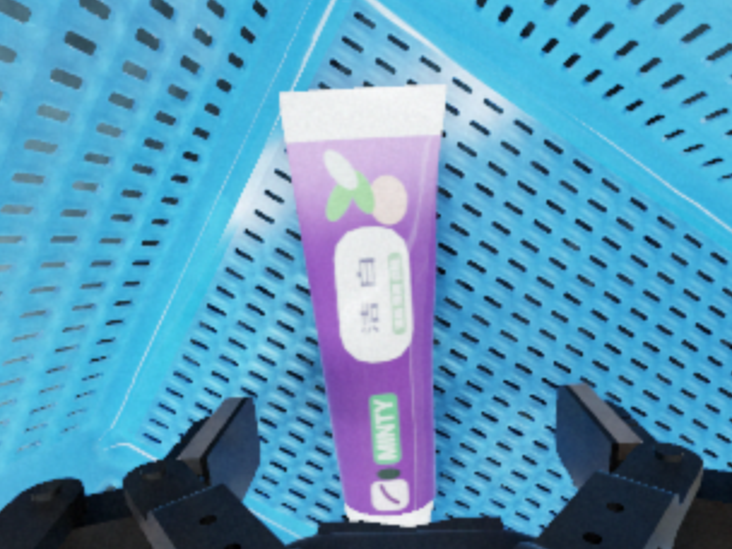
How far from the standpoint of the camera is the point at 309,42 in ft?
0.577

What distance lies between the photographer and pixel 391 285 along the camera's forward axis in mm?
163

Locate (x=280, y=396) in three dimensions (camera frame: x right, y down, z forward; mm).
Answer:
(-32, 49, 195)

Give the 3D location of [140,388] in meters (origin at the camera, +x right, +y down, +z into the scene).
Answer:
(-0.085, 0.046, 0.197)

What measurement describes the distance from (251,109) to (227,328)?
0.075 m

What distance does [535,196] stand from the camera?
0.590 feet

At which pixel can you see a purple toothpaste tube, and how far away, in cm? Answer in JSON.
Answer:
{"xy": [381, 415], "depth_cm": 16.5}

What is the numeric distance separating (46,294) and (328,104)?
3.81 inches

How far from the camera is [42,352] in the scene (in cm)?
14.9

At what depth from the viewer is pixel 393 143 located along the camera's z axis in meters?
0.169

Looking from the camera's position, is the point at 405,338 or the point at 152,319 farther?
the point at 152,319

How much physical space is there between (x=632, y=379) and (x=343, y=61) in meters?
0.152

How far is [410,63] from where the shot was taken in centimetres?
17.5

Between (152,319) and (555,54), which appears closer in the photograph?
(555,54)

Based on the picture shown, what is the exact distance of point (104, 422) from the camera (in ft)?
0.645

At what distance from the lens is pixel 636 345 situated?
0.186 m

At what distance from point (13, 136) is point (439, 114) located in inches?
4.49
